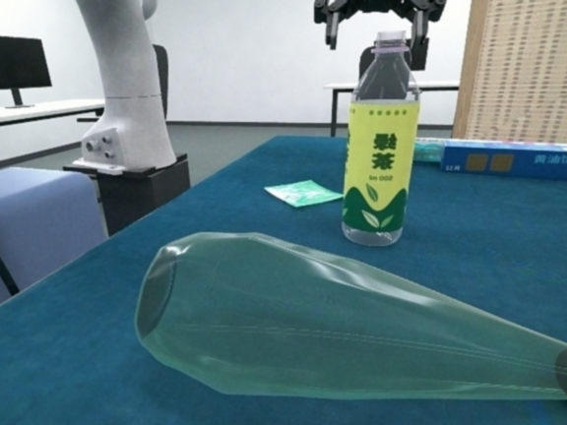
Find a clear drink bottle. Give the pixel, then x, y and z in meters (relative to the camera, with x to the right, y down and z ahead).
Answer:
[375, 216], at (0.095, 0.005, 0.374)

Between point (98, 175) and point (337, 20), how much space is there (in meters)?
0.55

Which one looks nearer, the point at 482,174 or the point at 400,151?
the point at 400,151

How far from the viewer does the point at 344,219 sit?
40.3 cm

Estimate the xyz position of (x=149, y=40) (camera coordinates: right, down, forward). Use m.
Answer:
(-0.252, -0.322, 0.630)

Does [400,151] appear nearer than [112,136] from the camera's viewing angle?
Yes

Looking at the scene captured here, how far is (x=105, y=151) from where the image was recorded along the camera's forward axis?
2.231 ft

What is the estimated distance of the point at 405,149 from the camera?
0.35 meters

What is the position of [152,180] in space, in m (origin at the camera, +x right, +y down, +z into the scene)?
(-0.260, -0.063, 0.665)

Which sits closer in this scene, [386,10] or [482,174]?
[386,10]

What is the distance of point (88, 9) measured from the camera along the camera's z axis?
54.2 centimetres

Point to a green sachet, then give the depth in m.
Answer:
[304, 192], 0.551 m

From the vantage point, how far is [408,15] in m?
0.43

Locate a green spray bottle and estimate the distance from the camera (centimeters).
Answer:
(310, 341), 16.9 centimeters

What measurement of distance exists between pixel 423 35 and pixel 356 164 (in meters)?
0.17

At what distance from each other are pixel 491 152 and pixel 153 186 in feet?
2.02

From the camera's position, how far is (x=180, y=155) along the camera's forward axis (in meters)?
0.77

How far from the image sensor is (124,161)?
65.9 cm

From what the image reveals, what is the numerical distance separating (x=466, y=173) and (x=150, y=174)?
590mm

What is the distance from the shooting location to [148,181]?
0.67 meters
